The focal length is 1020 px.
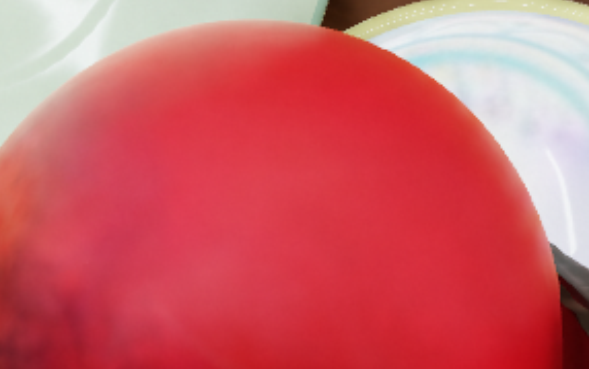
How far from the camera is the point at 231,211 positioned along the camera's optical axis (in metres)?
0.095

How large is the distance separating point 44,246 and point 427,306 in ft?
0.121

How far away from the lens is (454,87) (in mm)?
239

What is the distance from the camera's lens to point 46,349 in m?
0.096

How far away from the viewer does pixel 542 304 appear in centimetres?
11.0

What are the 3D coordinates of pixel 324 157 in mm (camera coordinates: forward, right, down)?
(100, 3, -3)

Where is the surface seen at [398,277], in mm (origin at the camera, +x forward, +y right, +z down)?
(96, 10, 9)

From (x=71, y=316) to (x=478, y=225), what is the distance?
1.63 inches

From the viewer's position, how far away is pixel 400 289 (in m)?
0.096

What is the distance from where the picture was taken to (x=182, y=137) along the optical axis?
10.1 centimetres

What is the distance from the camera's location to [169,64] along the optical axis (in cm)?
11.1

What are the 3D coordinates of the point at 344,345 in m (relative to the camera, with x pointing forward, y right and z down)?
(0.094, 0.005, 0.015)

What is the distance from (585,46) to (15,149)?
0.454 ft

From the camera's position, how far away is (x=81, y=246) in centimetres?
9.6

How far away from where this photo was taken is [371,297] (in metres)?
0.095
